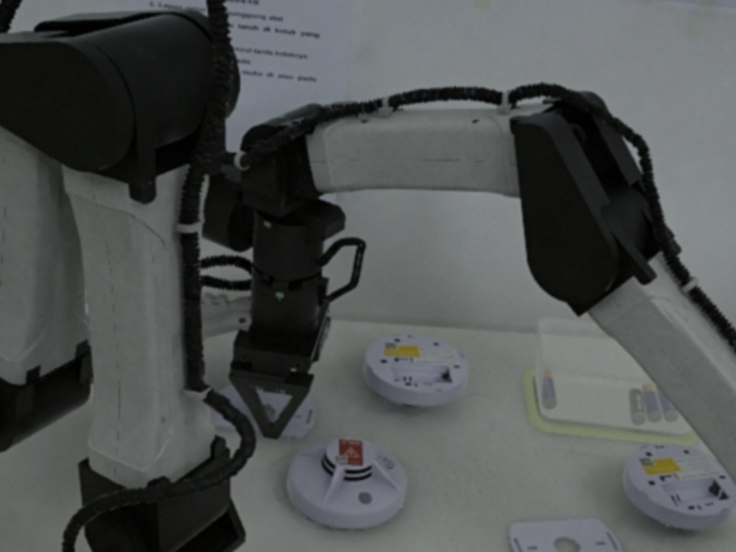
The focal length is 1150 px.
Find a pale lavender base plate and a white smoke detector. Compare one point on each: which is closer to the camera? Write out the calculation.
Pale lavender base plate: at (601, 548), depth ~ 94.2 cm
White smoke detector: at (418, 372), depth ~ 107.0 cm
Comparison: 94.2 < 107.0
Closer to the camera: pale lavender base plate
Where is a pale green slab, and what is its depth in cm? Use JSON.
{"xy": [598, 432], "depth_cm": 108.1}
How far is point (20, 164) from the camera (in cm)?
61.6
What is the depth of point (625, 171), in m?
0.792
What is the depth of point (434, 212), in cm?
116.4
